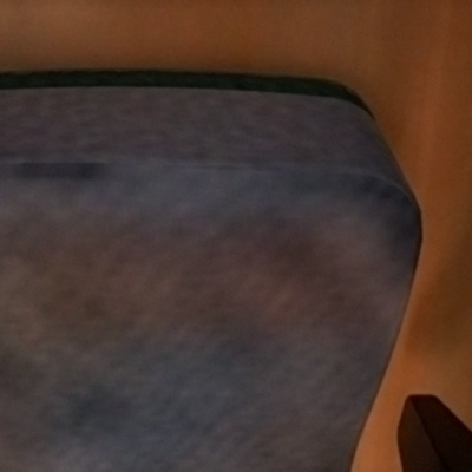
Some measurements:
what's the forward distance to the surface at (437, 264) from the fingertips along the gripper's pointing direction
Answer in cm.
1.2 cm.
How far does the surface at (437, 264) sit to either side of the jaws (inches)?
Right 1.9 in.
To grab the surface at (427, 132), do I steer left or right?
Right.
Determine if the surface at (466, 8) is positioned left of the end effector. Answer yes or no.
No.
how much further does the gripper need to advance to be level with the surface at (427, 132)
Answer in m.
0.013 m.
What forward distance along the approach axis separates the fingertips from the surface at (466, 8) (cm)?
1.3 cm.
